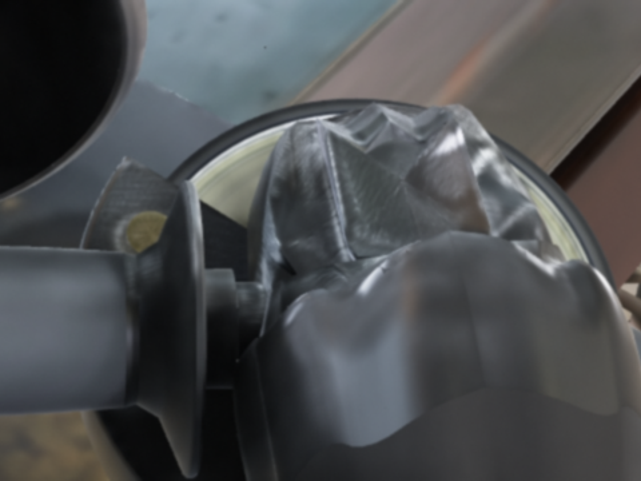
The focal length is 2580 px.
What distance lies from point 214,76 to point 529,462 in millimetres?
241

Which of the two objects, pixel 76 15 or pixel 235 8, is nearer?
pixel 76 15

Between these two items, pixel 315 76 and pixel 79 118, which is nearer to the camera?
pixel 79 118

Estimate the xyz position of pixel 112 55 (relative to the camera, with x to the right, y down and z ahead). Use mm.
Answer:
(-46, -41, 570)

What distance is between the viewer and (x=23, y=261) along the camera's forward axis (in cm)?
47.6

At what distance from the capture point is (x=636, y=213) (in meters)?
0.954

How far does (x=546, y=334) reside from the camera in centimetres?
44.1

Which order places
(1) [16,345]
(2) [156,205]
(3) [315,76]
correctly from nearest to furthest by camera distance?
1. (1) [16,345]
2. (2) [156,205]
3. (3) [315,76]

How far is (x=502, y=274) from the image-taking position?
44.4cm

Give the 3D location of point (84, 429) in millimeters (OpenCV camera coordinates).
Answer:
(-51, 41, 556)

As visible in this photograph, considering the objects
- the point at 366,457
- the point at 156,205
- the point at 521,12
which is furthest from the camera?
the point at 521,12

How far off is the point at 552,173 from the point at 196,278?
41.7 centimetres

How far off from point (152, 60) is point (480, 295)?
0.230m

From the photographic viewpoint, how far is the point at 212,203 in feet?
1.814

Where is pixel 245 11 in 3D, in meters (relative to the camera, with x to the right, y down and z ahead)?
(-0.020, -0.060, 0.671)

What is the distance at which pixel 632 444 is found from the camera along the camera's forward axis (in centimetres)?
44.6

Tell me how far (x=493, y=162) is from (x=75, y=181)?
5.65 inches

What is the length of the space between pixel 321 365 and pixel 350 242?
0.040 meters

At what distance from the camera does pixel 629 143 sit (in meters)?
0.904

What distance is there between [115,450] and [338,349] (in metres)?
0.086

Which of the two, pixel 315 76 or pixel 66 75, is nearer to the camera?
pixel 66 75

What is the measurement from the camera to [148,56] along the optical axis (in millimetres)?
656

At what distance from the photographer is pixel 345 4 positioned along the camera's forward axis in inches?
26.64
